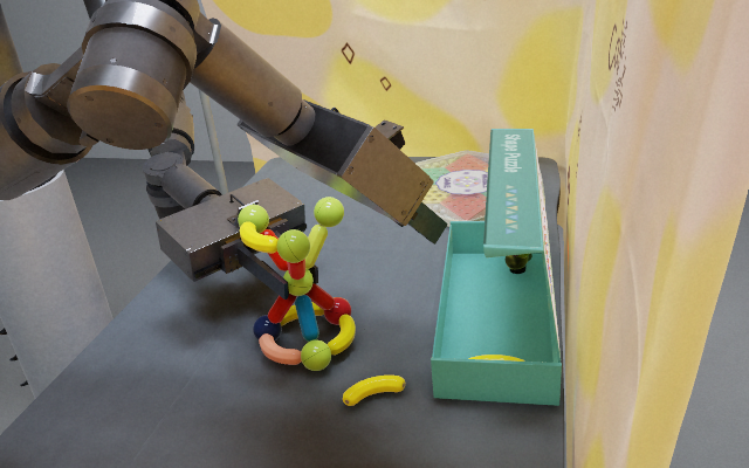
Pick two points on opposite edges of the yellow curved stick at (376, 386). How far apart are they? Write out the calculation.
Physical size ≈ 6.6 cm
Opposite edges: (342, 397), (403, 379)
Size in pixels = √((403 - 342)² + (397 - 379)²) = 64 px
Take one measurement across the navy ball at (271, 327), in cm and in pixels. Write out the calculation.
Physical size ≈ 3.4 cm
Opposite edges: (253, 326), (281, 328)
Size in pixels = √((281 - 253)² + (328 - 326)²) = 28 px
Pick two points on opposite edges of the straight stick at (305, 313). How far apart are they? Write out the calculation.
Physical size ≈ 5.1 cm
Opposite edges: (301, 296), (312, 340)
Size in pixels = √((312 - 301)² + (340 - 296)²) = 45 px
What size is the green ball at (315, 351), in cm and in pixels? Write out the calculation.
Physical size ≈ 3.3 cm
Opposite edges: (315, 340), (315, 370)
Size in pixels = 370 - 340 = 30 px
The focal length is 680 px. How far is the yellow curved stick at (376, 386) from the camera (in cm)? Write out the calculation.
Distance from the camera = focal length · physical size / size in pixels = 680 · 6.6 / 64 = 70.1 cm
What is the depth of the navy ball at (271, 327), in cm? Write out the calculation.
Distance from the camera = focal length · physical size / size in pixels = 680 · 3.4 / 28 = 82.6 cm
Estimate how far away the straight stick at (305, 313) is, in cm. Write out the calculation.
Distance from the camera = focal length · physical size / size in pixels = 680 · 5.1 / 45 = 77.1 cm
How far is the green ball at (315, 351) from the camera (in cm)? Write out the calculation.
Distance from the camera = focal length · physical size / size in pixels = 680 · 3.3 / 30 = 74.8 cm
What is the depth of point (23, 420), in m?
0.736
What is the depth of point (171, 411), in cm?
72.8
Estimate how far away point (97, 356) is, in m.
0.829
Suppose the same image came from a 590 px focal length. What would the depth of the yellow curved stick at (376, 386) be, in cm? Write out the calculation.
Distance from the camera = focal length · physical size / size in pixels = 590 · 6.6 / 64 = 60.8 cm
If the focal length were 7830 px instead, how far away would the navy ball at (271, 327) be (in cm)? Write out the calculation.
Distance from the camera = focal length · physical size / size in pixels = 7830 · 3.4 / 28 = 950.8 cm
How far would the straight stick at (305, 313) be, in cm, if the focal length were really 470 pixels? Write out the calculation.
Distance from the camera = focal length · physical size / size in pixels = 470 · 5.1 / 45 = 53.3 cm
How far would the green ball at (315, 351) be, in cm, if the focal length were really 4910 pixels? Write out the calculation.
Distance from the camera = focal length · physical size / size in pixels = 4910 · 3.3 / 30 = 540.1 cm
